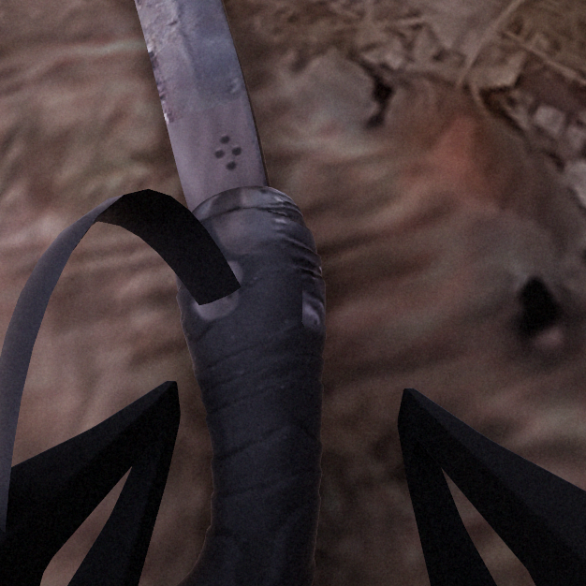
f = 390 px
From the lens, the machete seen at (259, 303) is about 97 mm away.
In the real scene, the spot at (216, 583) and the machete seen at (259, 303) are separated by 64 mm, point to point.
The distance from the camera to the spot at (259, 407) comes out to 95 mm.
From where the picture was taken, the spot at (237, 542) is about 90 mm away.
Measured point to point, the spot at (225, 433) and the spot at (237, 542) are 24 mm apart.
